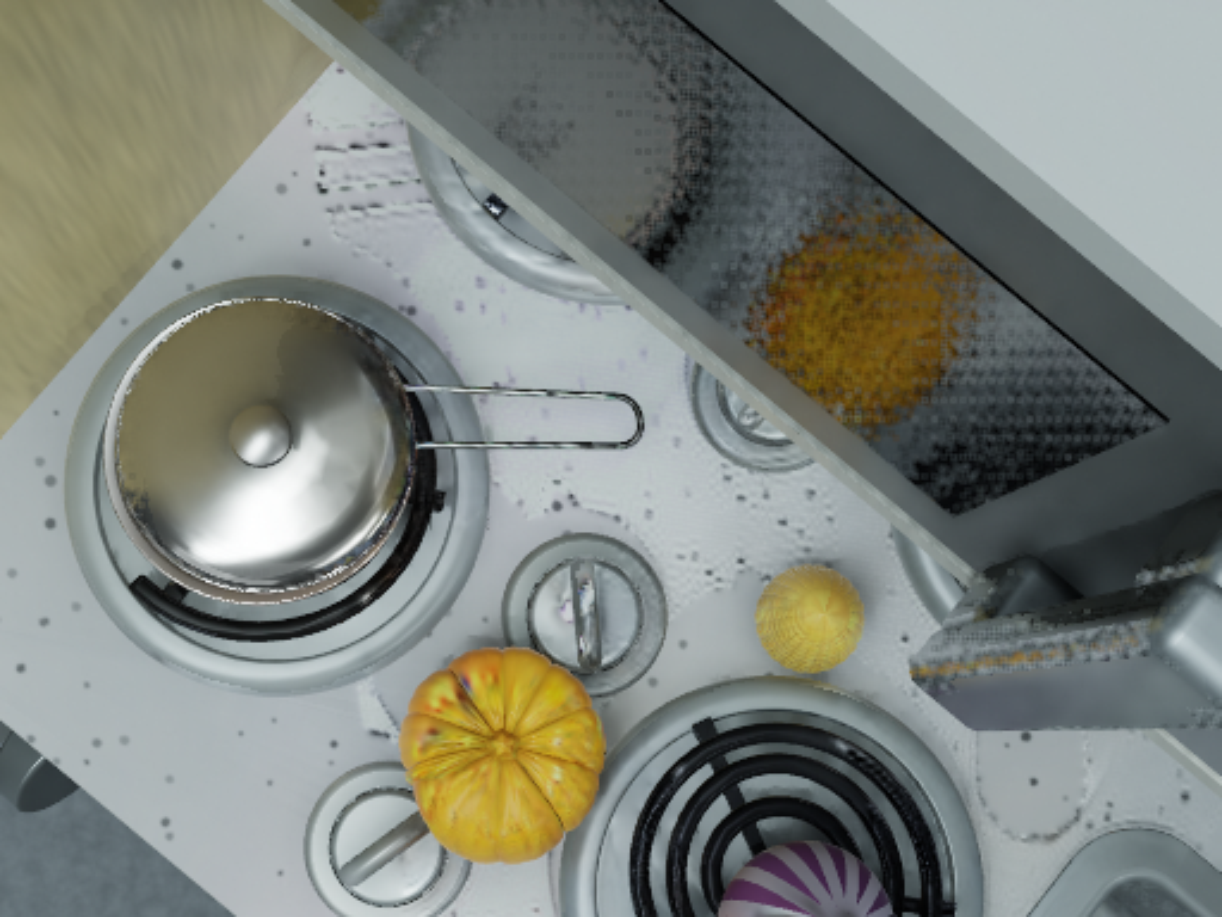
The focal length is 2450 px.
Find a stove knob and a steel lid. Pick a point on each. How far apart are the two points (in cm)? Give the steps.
Stove knob: at (602, 605), depth ≈ 77.4 cm
Steel lid: at (223, 407), depth ≈ 72.4 cm
Gap across the image ≈ 12.8 cm
Depth gap = 77.4 - 72.4 = 5.0 cm
Total distance = √(gap across the image² + depth gap²) = √(12.8² + 5.0²) = 13.7 cm
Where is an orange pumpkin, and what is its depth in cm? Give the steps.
Position in the image: (480, 796)
Edge pixels: (423, 680), (512, 864)
Apparent size = √((512 - 423)² + (864 - 680)²) = 204 px
Actual size ≈ 6.2 cm
Depth = focal length · actual size / apparent size = 2450 · 6.2 / 204 = 74.5 cm
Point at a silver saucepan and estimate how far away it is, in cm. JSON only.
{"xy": [144, 548], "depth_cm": 72.8}
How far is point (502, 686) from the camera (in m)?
0.739
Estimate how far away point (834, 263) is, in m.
0.379
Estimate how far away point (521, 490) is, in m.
0.789
